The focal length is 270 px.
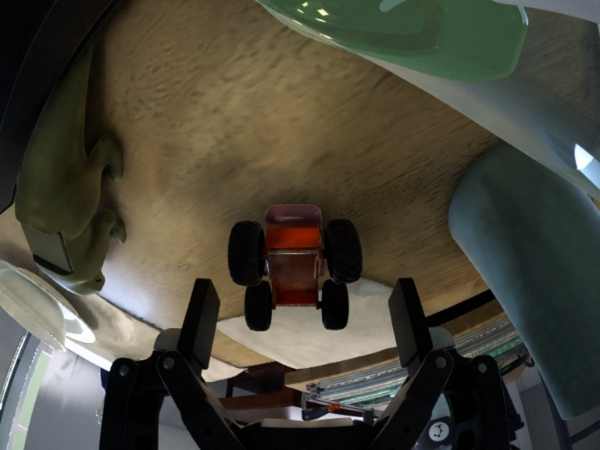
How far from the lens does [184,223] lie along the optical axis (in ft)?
0.486

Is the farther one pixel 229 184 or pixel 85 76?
pixel 229 184

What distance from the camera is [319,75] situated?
96mm

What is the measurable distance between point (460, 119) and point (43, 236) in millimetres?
204

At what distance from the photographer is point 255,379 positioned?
1.734m

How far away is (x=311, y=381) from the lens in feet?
1.616

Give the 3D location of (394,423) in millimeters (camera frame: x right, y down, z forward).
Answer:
(29, 61, 63)

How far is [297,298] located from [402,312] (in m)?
0.059

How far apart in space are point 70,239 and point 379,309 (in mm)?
215

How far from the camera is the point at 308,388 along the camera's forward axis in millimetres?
491

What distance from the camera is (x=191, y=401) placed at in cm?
7.1

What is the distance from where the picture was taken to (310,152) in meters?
0.120

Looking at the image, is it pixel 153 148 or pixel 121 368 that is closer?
pixel 121 368

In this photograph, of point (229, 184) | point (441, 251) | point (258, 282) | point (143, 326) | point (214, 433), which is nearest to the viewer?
point (214, 433)

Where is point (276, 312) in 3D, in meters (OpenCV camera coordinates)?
(-0.019, 0.070, 0.205)

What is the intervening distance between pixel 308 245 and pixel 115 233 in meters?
0.126

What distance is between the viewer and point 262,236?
0.120 meters
